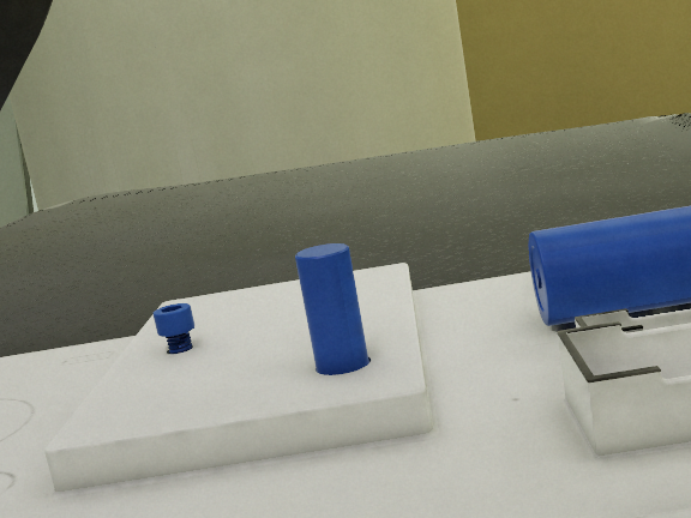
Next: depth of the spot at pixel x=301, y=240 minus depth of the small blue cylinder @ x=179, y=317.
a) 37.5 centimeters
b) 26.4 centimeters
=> b
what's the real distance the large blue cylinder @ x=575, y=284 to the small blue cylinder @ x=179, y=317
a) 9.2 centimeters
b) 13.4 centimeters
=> b
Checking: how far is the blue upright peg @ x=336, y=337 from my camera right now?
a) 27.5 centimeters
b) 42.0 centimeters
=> a
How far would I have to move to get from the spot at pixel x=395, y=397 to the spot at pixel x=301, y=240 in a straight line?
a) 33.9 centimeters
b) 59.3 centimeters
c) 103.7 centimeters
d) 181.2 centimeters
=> a
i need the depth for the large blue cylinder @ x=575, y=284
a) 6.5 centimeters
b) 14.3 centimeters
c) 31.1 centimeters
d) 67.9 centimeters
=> c
